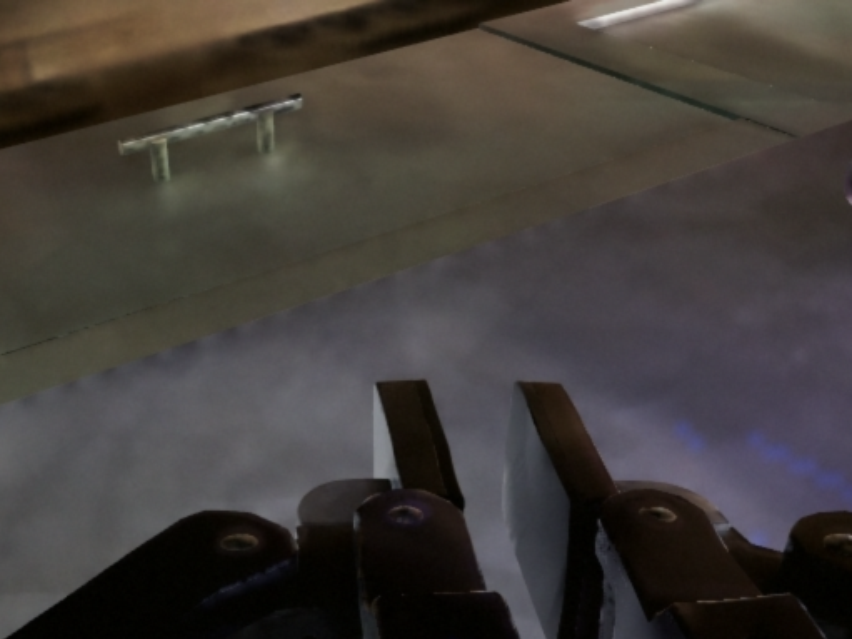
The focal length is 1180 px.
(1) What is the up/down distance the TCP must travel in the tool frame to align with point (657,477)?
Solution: Offset is 29 millimeters down.
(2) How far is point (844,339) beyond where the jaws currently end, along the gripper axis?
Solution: That'd be 87 millimeters.
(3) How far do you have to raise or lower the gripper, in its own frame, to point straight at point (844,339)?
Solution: The gripper's vertical error to point (844,339), expressed in its own frame, is 17 millimeters down.
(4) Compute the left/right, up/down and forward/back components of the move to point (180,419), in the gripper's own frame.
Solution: The gripper should go 48 millimeters to the left, 31 millimeters down and 80 millimeters forward.
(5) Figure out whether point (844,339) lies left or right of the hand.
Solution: Right for point (844,339).
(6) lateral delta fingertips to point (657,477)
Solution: That's 46 millimeters to the right.
